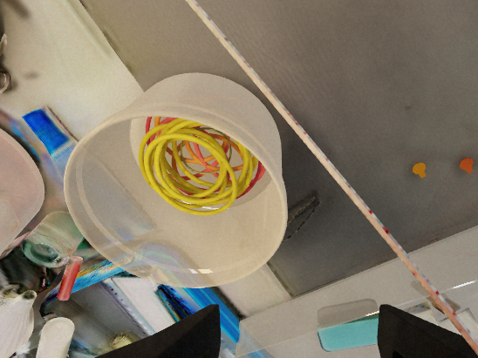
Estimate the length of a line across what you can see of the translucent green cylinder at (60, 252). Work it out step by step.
Real size: about 3.0 cm
Edge pixels: (39, 223), (77, 275)
Size in pixels = sqrt((77 - 39)^2 + (275 - 223)^2) = 64 px
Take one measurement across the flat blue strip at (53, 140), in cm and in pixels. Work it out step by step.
Real size: about 1.2 cm
Edge pixels: (44, 146), (67, 131)
Size in pixels = sqrt((67 - 44)^2 + (146 - 131)^2) = 27 px
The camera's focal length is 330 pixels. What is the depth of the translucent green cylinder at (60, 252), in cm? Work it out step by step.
Distance = focal length * real size / size in pixels = 330 * 3.0 / 64 = 15.5 cm
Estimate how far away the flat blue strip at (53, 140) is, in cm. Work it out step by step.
Distance = focal length * real size / size in pixels = 330 * 1.2 / 27 = 14.7 cm
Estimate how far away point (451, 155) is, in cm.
14.8
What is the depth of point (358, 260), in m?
0.181
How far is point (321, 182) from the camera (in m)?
0.154
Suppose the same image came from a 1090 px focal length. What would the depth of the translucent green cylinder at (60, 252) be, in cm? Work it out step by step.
Distance = focal length * real size / size in pixels = 1090 * 3.0 / 64 = 51.1 cm
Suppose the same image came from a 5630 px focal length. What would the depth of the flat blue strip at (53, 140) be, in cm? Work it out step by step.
Distance = focal length * real size / size in pixels = 5630 * 1.2 / 27 = 250.2 cm
